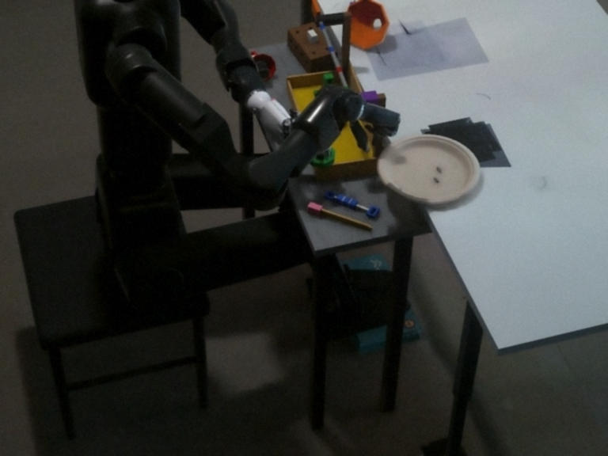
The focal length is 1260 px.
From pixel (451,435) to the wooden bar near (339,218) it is 0.59m.
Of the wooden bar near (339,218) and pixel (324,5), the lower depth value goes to the wooden bar near (339,218).
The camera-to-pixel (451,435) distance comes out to 2.89m.
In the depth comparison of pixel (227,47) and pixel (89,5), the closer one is pixel (89,5).
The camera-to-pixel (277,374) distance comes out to 3.28m.
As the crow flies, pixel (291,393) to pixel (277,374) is 0.07m.
